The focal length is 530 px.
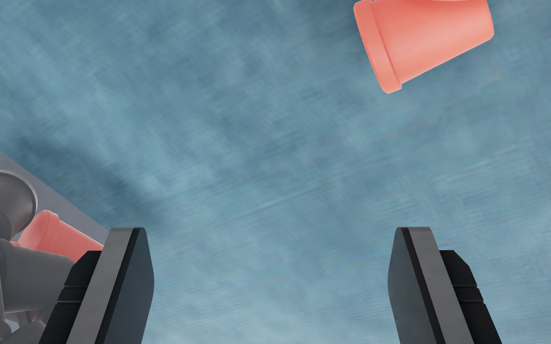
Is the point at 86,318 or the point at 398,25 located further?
the point at 398,25

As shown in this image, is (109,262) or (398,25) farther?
(398,25)

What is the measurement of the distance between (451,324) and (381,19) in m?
0.089

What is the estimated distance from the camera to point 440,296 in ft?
0.337

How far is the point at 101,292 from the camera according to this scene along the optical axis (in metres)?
0.103

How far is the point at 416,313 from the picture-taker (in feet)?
0.351

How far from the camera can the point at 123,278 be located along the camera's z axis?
0.349 feet

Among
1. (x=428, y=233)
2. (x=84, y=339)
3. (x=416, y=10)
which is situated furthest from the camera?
(x=416, y=10)

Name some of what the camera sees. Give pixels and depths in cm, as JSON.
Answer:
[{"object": "small red tapered container", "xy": [428, 43], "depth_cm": 15.0}]

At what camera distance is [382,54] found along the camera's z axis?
15.0 centimetres

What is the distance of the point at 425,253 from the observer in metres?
0.112

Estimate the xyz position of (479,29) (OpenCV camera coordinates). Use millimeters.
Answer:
(56, -39, 148)

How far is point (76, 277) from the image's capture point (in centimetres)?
11.2

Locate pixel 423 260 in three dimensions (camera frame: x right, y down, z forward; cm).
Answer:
(3.1, 1.8, 11.1)

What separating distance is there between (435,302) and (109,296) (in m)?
0.062

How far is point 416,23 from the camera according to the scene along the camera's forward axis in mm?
148
